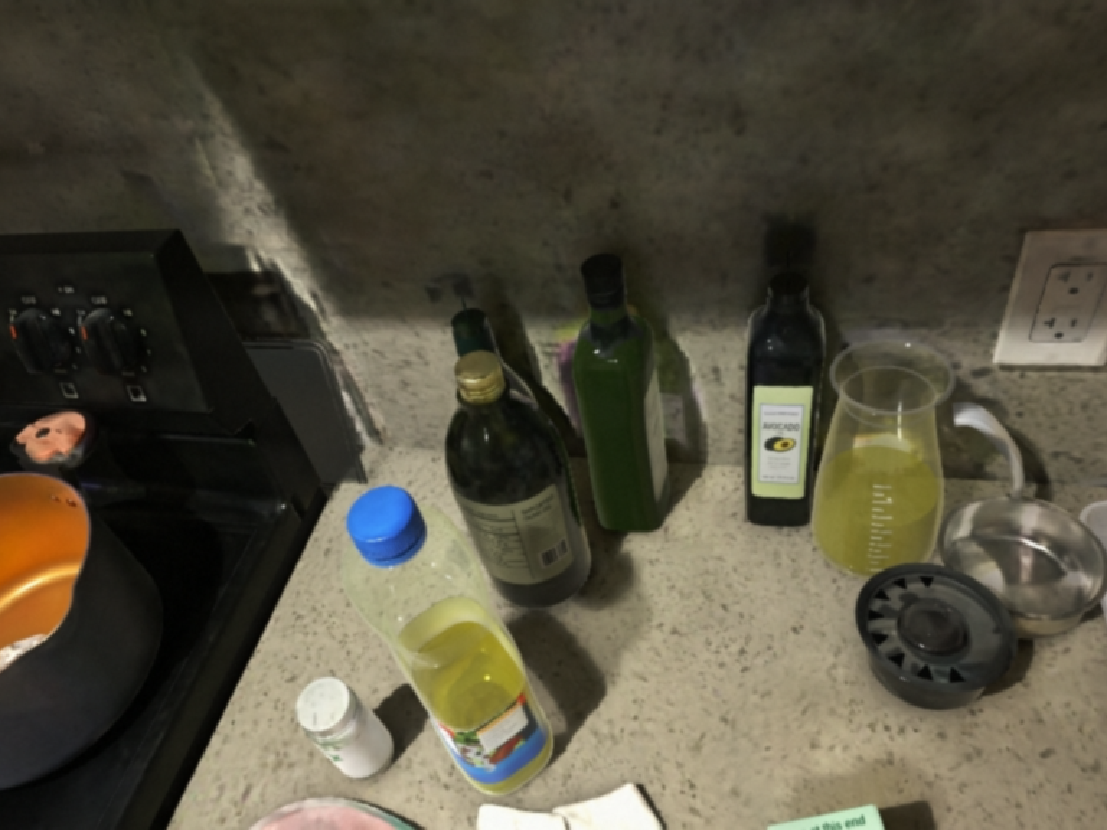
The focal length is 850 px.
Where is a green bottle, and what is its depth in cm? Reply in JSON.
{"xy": [627, 431], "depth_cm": 67.2}
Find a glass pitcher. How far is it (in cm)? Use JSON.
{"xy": [887, 427], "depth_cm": 57.6}
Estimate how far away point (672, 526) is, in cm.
76.4
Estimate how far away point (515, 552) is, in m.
0.67
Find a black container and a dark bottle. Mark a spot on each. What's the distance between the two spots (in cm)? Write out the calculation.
Black container: pixel (957, 633), depth ~ 59.5 cm
Dark bottle: pixel (786, 345), depth ~ 59.8 cm
Offset in the image plane ~ 23.5 cm
Depth offset = 59.8 - 59.5 = 0.3 cm
Total distance = sqrt(offset in the image plane**2 + depth offset**2) = sqrt(23.5**2 + 0.3**2) = 23.5 cm
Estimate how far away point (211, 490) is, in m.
0.83
